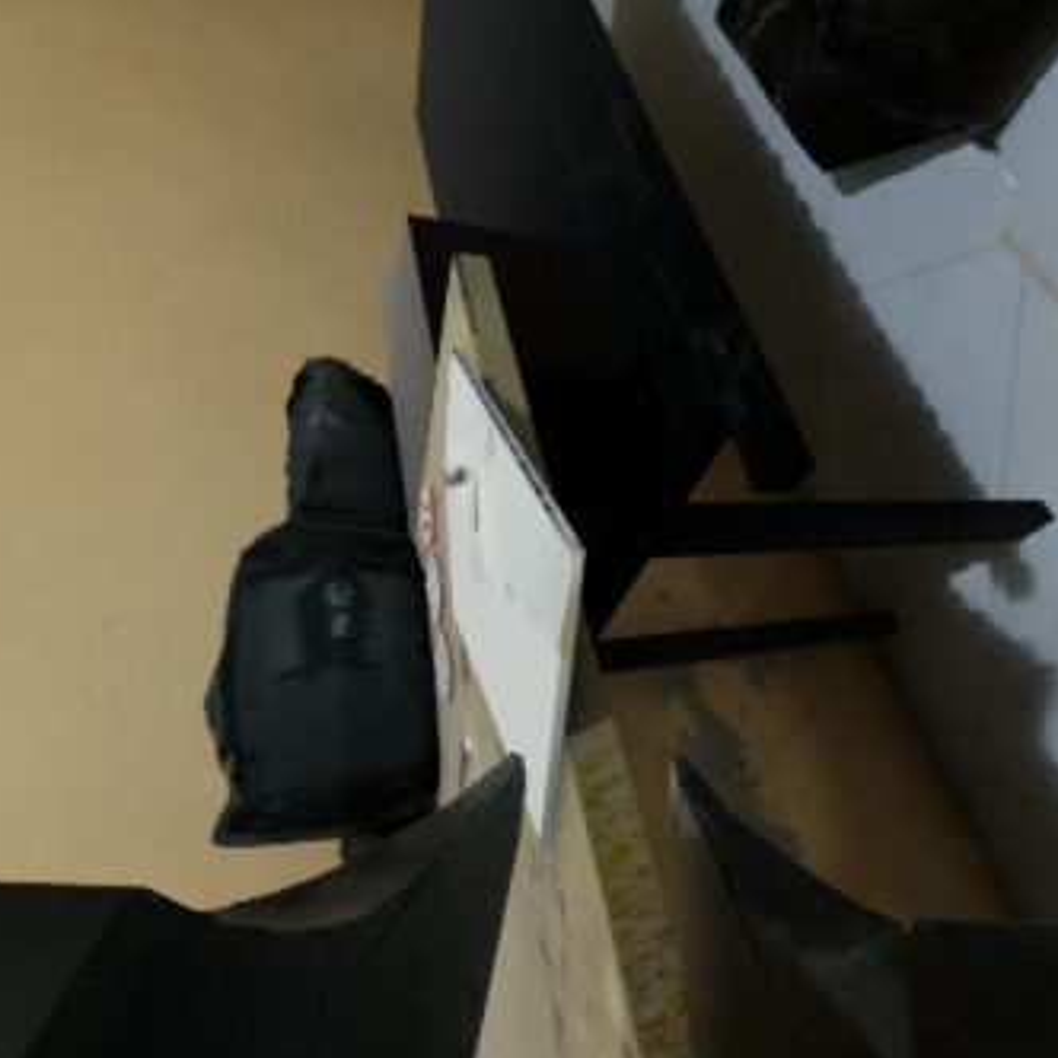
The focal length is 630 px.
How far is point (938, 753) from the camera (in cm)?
81.7
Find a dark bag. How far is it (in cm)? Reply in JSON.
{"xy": [323, 623], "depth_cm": 42.9}
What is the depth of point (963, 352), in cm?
75.6
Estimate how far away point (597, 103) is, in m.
0.472
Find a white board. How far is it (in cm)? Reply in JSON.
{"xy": [501, 584], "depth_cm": 24.6}
